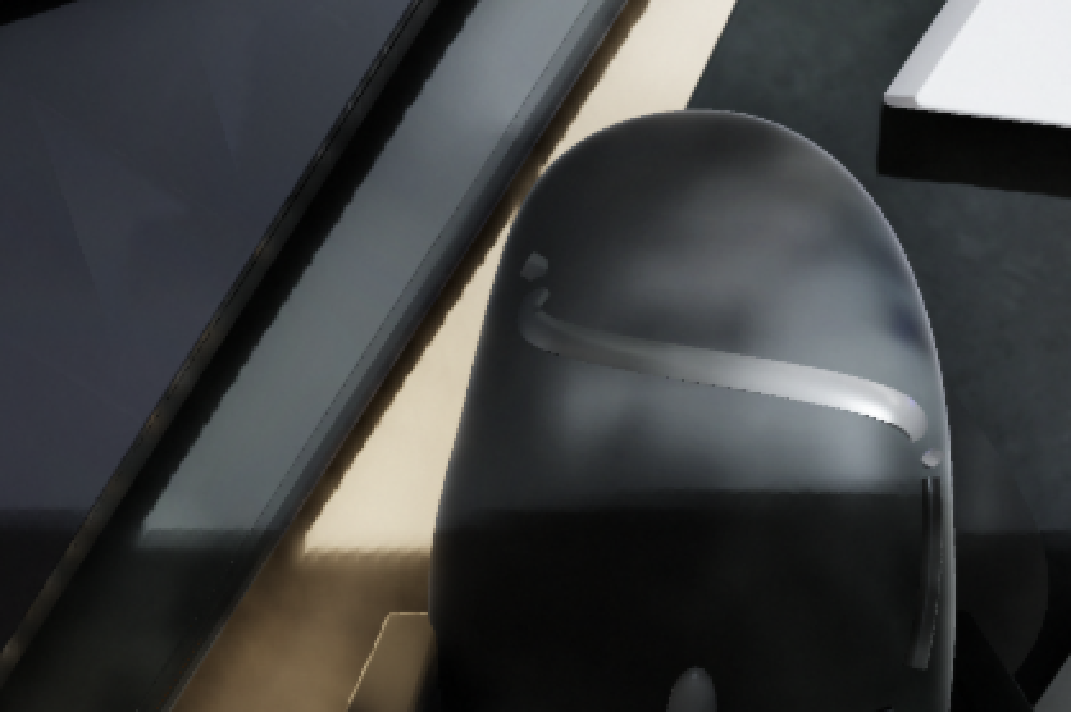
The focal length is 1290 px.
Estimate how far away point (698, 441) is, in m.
0.133
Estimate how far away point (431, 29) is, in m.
0.147
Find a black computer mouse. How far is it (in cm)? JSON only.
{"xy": [664, 600], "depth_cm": 13.4}
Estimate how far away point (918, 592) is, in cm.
12.9
